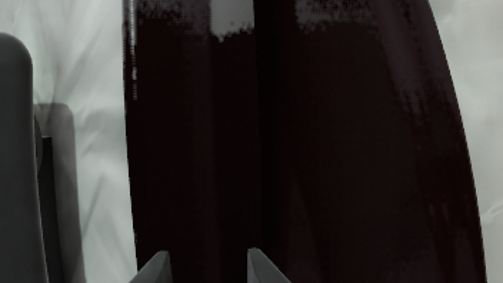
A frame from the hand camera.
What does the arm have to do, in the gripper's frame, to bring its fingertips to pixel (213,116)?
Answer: right: 0.3 cm, up: 1.2 cm, forward: 8.8 cm
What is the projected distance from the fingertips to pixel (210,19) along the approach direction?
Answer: 10.0 cm
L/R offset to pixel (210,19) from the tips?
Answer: right: 0.2 cm
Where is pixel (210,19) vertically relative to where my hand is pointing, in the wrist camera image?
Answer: up: 5.4 cm
